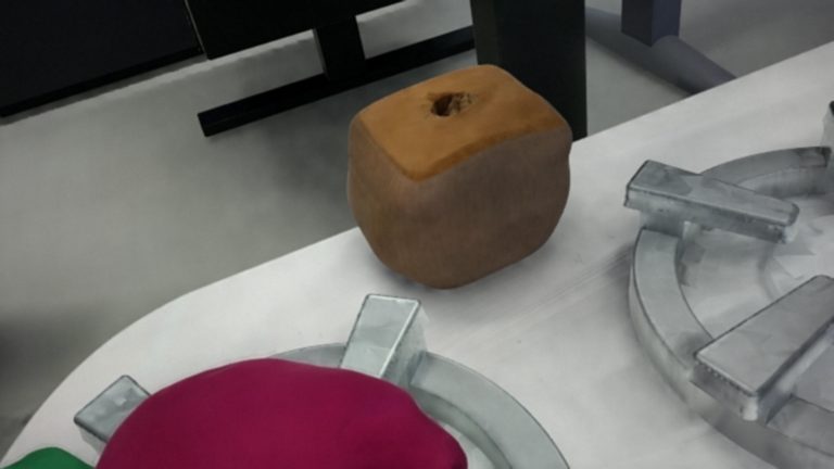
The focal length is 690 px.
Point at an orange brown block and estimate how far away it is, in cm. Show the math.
Position in the image: (476, 212)
Edges: (356, 223), (568, 125)
Size in pixels = sqrt((568 - 356)**2 + (223 - 125)**2) = 234 px
Real size ~ 7.3 cm
Depth = focal length * real size / size in pixels = 690 * 7.3 / 234 = 21.5 cm
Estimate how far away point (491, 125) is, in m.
0.205
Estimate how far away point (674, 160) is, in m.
0.267
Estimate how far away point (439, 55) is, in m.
1.392
